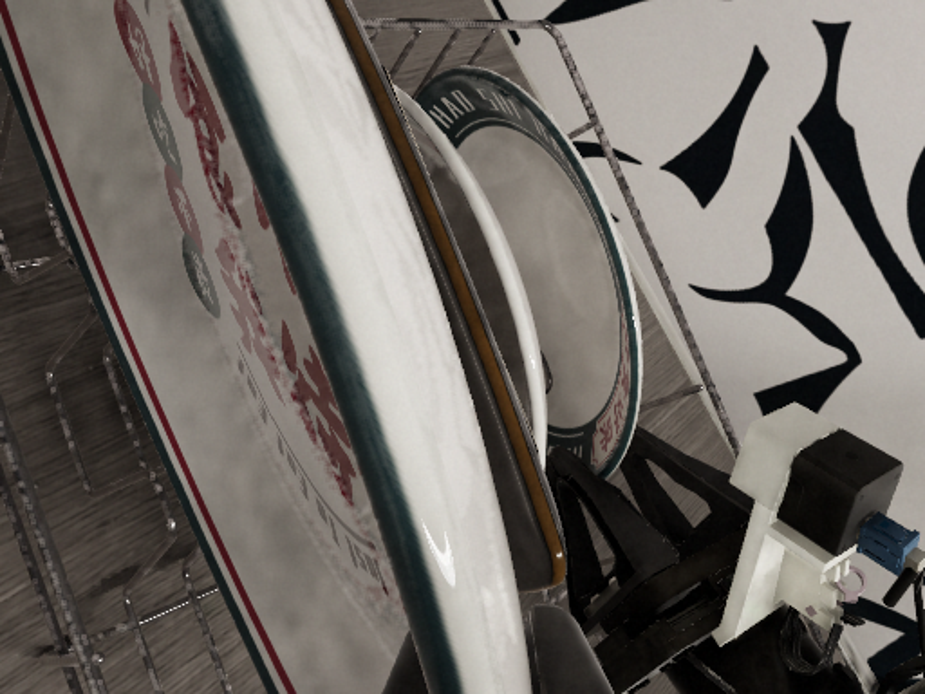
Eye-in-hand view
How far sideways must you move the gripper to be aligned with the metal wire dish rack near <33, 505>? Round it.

12 cm left

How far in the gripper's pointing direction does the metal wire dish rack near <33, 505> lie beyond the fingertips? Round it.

approximately 13 cm

